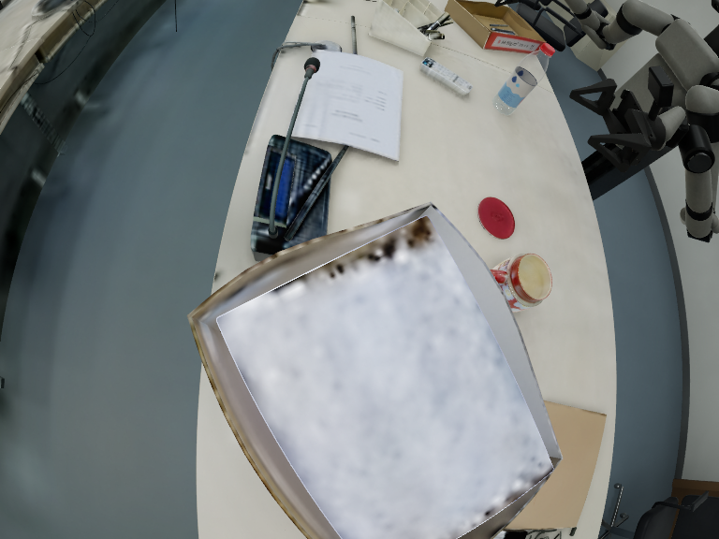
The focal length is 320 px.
What's the distance to point 264,250 from the camera position?
[A] 0.426 m [B] 0.283 m
Answer:
[A] 0.426 m
Is the camera more than 1.1 m away from the clear water bottle at 533,72?
[A] Yes [B] No
Answer:
[B] No
Can you tell me which is farther away, the long white block at 465,86 or point 531,21?
[A] point 531,21 [B] the long white block at 465,86
Answer:
[A] point 531,21
Distance from the clear water bottle at 533,72 to point 264,250?
[A] 1.320 m [B] 0.342 m [C] 0.672 m
Answer:
[C] 0.672 m
Checking: how far is point 346,533 from my camera right now?
[A] 0.320 m [B] 0.143 m [C] 0.214 m [D] 0.478 m
Answer:
[C] 0.214 m
Do you think point 348,136 or point 493,456 is closer to the camera?
[A] point 493,456 [B] point 348,136
Answer:
[A] point 493,456
From the camera, how far is point 487,527?
[A] 0.160 m [B] 0.327 m [C] 0.228 m
Answer:
[C] 0.228 m
